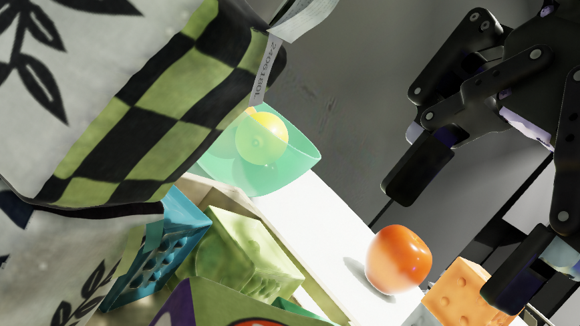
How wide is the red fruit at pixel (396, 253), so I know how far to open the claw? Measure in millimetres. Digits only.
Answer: 72
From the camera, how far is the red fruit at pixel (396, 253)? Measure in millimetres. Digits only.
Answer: 610
